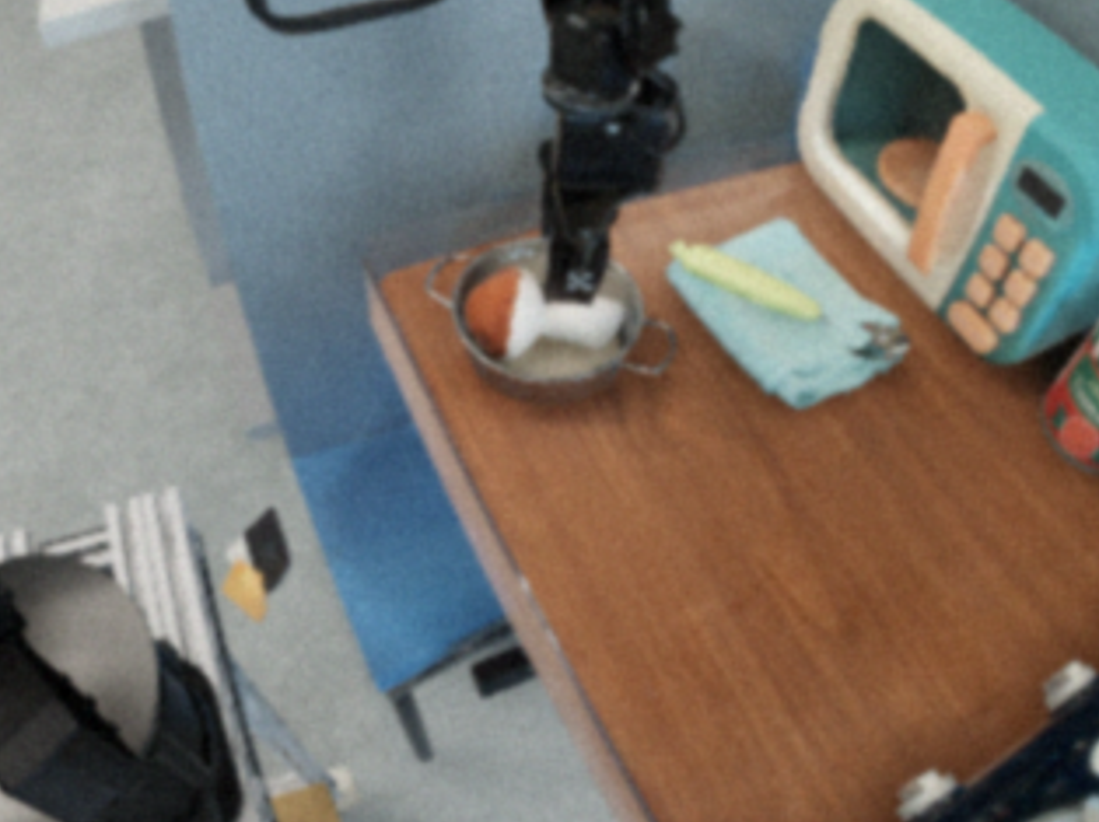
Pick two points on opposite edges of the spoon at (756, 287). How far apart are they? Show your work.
Actual span ≈ 9.5 cm
Endpoints: (672, 244), (818, 318)
Span in the image = √((818 − 672)² + (318 − 244)²) = 164 px
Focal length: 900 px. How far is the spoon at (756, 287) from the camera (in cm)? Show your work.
Depth = focal length × actual span / span in the image = 900 × 9.5 / 164 = 52.1 cm
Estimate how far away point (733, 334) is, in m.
0.49
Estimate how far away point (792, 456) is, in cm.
45.5
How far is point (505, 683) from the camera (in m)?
0.99
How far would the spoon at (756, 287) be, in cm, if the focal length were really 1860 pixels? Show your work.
Depth = focal length × actual span / span in the image = 1860 × 9.5 / 164 = 107.7 cm
